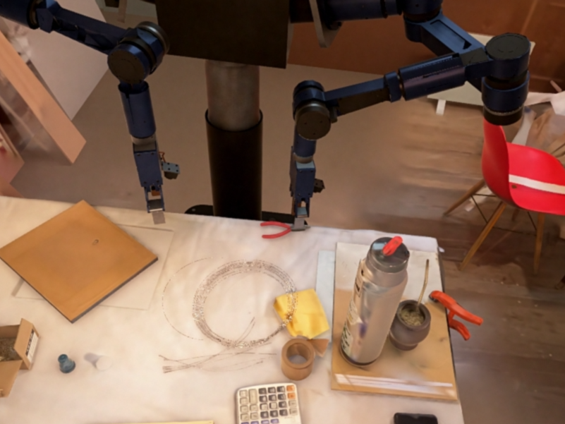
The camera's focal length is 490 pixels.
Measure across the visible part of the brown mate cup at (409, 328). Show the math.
True size ≈ 10.1 cm
Endpoints: (402, 349), (419, 304)
Size in the image = √((419 - 402)² + (349 - 304)²) = 48 px
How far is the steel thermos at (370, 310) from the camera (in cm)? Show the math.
True size ≈ 7.9 cm
Endpoints: (349, 303), (393, 318)
Size in the image = √((393 - 349)² + (318 - 303)²) = 46 px
Depth = focal length × true size / size in the image = 490 × 7.9 / 46 = 84.2 cm
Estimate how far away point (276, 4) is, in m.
1.032
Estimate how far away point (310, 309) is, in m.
1.020
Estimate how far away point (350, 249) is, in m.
1.149
